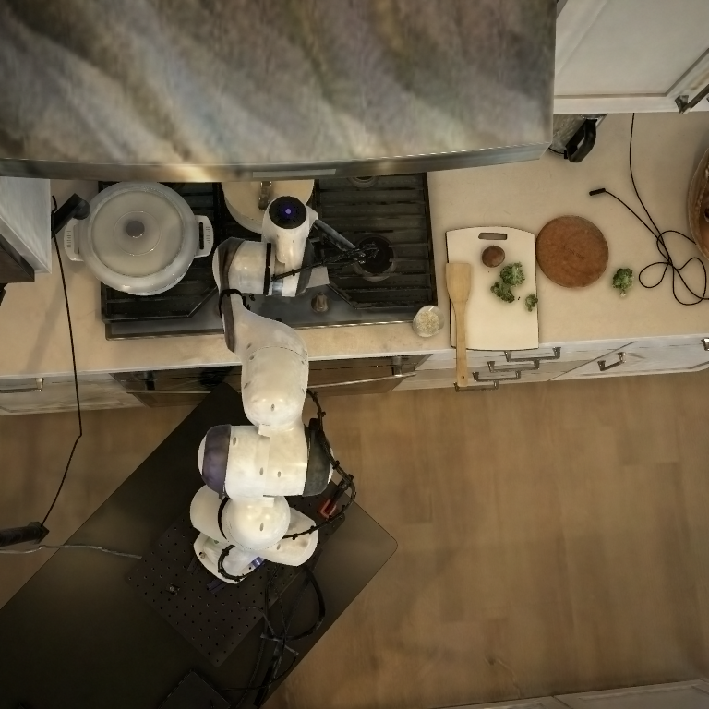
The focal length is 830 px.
Query: Measure how far the spot at pixel (336, 162) and the round trivet at pixel (584, 257) are from each other. Use m.
Result: 1.09
Query: Between the hob grate at pixel (375, 305) and the oven door at pixel (330, 377), what's closest to the camera?
Result: hob grate
Query: Could you estimate how far the spot at pixel (500, 386) is from the camera, in m?
Result: 2.94
Query: Could you estimate how much farther the chopping board at pixel (483, 308) is from the camera than the spot at pixel (554, 26), in m?
Result: 0.86
